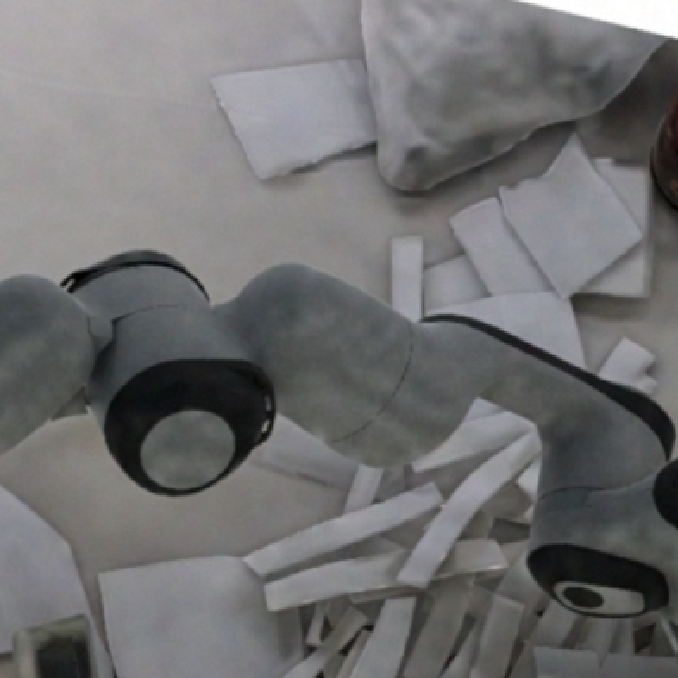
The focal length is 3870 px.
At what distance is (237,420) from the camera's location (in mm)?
2694

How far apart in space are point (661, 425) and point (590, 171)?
1.509 feet

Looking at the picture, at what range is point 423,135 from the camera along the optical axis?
339.0 centimetres

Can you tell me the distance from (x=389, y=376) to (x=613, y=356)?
0.559m

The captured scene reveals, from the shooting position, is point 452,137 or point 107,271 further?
point 452,137

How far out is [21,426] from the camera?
2714 millimetres

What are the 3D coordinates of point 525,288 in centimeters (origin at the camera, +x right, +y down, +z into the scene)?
(16.0, -4.3, 332.5)

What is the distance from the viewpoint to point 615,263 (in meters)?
3.342

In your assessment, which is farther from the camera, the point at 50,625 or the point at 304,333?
the point at 50,625

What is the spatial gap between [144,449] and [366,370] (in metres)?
0.181

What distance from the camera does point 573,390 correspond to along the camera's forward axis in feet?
9.660

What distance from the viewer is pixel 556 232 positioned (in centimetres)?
335.1

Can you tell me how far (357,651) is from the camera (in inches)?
122.28

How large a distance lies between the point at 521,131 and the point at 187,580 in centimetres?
54.5

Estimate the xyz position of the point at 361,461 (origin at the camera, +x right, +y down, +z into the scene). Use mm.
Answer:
(16, 89, 2822)

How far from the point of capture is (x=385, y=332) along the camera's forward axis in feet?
9.097

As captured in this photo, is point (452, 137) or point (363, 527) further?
point (452, 137)
